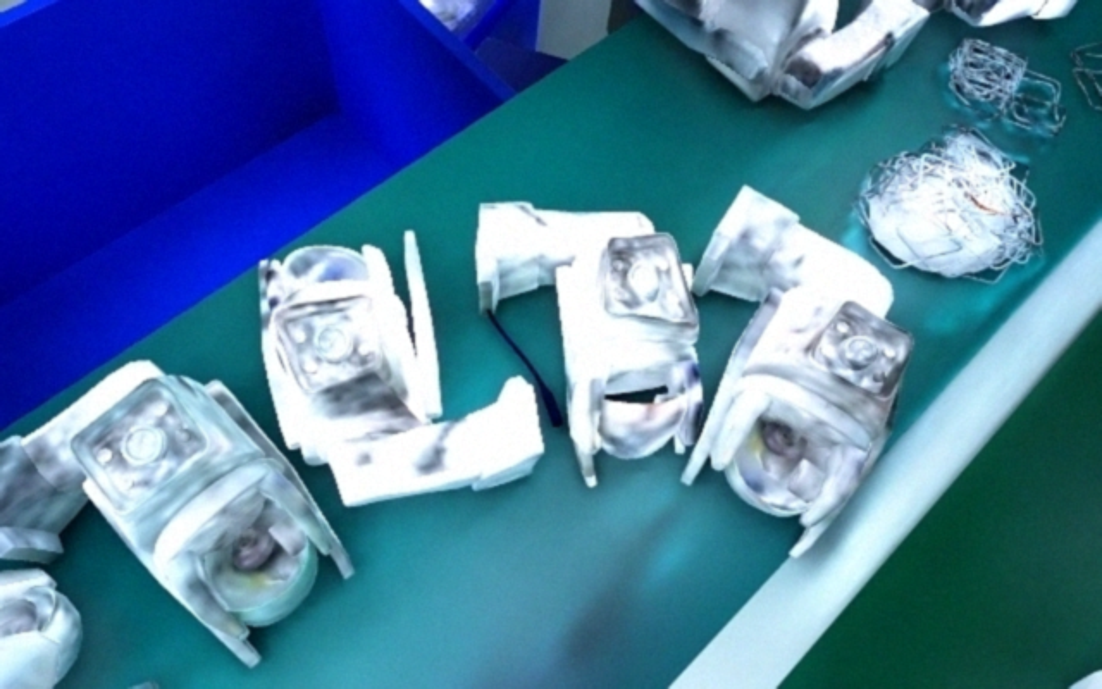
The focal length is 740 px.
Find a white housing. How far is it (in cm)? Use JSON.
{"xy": [338, 381], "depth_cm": 42.9}
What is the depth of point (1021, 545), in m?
0.529
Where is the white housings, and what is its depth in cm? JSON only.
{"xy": [810, 417], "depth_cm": 47.3}
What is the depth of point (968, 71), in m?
0.693
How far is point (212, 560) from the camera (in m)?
0.456
